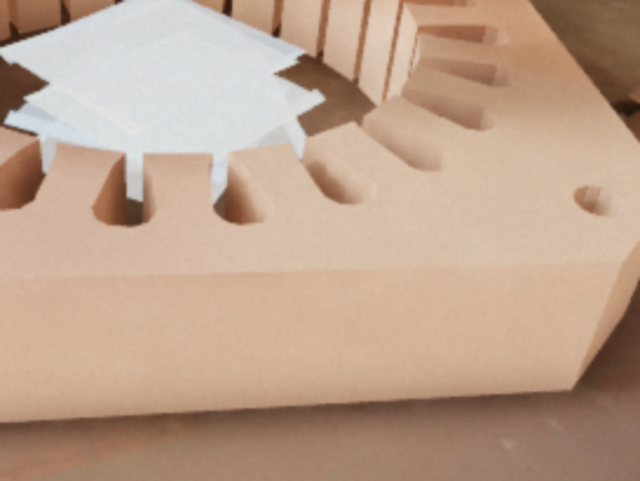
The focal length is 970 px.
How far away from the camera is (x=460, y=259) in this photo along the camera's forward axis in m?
0.111

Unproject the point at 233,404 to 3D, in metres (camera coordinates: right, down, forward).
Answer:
(-0.010, 0.020, 0.118)

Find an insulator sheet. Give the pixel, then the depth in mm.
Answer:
(123,48), 154 mm

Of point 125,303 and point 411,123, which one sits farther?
point 411,123

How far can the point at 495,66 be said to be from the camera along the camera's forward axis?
151mm

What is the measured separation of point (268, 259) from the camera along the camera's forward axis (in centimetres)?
10.7

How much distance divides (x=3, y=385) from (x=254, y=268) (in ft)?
0.104

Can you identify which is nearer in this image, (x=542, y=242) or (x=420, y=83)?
(x=542, y=242)

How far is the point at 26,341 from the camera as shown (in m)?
0.106

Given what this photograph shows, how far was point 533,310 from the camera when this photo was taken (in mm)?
117

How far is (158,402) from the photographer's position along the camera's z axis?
0.378ft

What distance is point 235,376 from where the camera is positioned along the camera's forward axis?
11.5 centimetres

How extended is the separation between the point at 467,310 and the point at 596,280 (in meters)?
0.016

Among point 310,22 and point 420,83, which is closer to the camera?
point 420,83

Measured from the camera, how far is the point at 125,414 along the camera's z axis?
0.116 m

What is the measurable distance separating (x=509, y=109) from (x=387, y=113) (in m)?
0.019

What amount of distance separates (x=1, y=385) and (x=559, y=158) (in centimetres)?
7.7

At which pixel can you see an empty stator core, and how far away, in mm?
(507, 212), 120 mm

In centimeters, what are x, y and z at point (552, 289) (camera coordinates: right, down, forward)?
(2.8, 0.6, 11.5)
